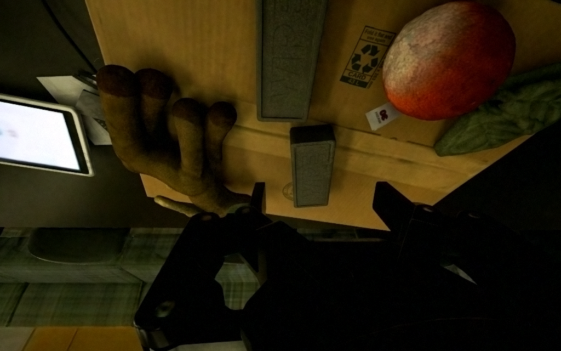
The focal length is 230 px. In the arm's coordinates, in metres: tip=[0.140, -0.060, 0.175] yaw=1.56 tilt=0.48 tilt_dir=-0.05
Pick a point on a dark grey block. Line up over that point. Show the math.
Dark grey block: pixel (295, 51)
Spot straight below the gripper: (307, 105)
Offset right in the picture ≈ -0.018 m
Offset up in the picture ≈ 0.064 m
Picture right, in the arm's axes = (cos(yaw), sin(yaw)) = (cos(1.56), sin(1.56)) = (0.011, 1.000)
Picture up, in the arm's axes = (-sin(yaw), cos(yaw)) = (-1.000, 0.011)
Move = offset right × picture right + offset up × picture up = -0.018 × (0.011, 1.000) + 0.064 × (-1.000, 0.011) = (-0.064, -0.017) m
Target = tip + move = (0.140, -0.060) + (-0.064, -0.017) = (0.076, -0.077) m
Distance to move = √((-0.064)² + (-0.017)²) = 0.066 m
Lined up to begin with (within 0.02 m)? 0.066 ≥ 0.02, so no
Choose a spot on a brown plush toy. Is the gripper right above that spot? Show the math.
Brown plush toy: pixel (138, 105)
Spot straight below the gripper: (307, 105)
Offset right in the picture ≈ -0.162 m
Offset up in the picture ≈ 0.014 m
Picture right, in the arm's axes = (cos(yaw), sin(yaw)) = (cos(1.56), sin(1.56)) = (0.011, 1.000)
Picture up, in the arm's axes = (-sin(yaw), cos(yaw)) = (-1.000, 0.011)
Move = offset right × picture right + offset up × picture up = -0.162 × (0.011, 1.000) + 0.014 × (-1.000, 0.011) = (-0.016, -0.162) m
Target = tip + move = (0.140, -0.060) + (-0.016, -0.162) = (0.124, -0.222) m
Distance to move = √((-0.016)² + (-0.162)²) = 0.163 m
Lined up (within 0.02 m)? 0.163 ≥ 0.02, so no
